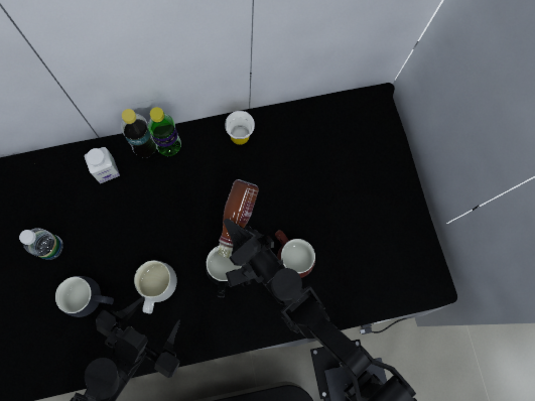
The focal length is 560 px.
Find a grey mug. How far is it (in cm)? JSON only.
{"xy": [70, 292], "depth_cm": 134.9}
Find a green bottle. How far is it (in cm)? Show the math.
Pixel: (164, 141)
Edge pixels: (152, 137), (175, 126)
Apparent size = √((175 − 152)² + (137 − 126)²) = 25 px
Real size ≈ 6.1 cm
Distance = focal length × real size ÷ apparent size = 560 × 6.1 ÷ 25 = 136.6 cm
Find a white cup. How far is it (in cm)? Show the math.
Pixel: (158, 285)
Edge pixels: (149, 261), (162, 301)
Apparent size = √((162 − 149)² + (301 − 261)²) = 42 px
Real size ≈ 9.8 cm
Distance = focal length × real size ÷ apparent size = 560 × 9.8 ÷ 42 = 130.7 cm
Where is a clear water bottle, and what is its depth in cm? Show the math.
Pixel: (42, 242)
Edge pixels: (34, 255), (47, 230)
Apparent size = √((47 − 34)² + (255 − 230)²) = 28 px
Real size ≈ 6.1 cm
Distance = focal length × real size ÷ apparent size = 560 × 6.1 ÷ 28 = 122.0 cm
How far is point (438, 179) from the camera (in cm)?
143.2
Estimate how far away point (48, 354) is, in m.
1.307
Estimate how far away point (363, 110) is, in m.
1.537
